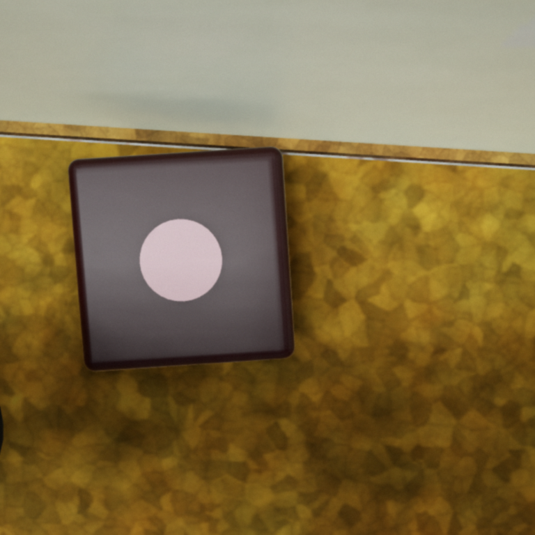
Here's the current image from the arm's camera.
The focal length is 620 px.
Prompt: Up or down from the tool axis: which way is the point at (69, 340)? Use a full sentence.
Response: For pointing at the point at (69, 340), the required vertical shift in the gripper frame is down.

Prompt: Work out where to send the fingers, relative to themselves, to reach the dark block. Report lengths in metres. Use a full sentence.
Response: The hand-frame displacement from the fingertips to the dark block is 0.023 metres left, 0.003 metres up and 0.022 metres forward.

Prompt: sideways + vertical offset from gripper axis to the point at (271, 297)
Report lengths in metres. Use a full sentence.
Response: The planar move that aligns the end effector with the point at (271, 297) is 0.003 metres left and 0.004 metres up.

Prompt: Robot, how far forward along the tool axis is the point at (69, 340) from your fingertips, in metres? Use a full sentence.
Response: The along-axis distance from the fingertips to the point at (69, 340) works out to 0.051 metres.

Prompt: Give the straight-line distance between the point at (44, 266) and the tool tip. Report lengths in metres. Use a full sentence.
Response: The distance separating the point at (44, 266) from the fingertips is 0.078 metres.

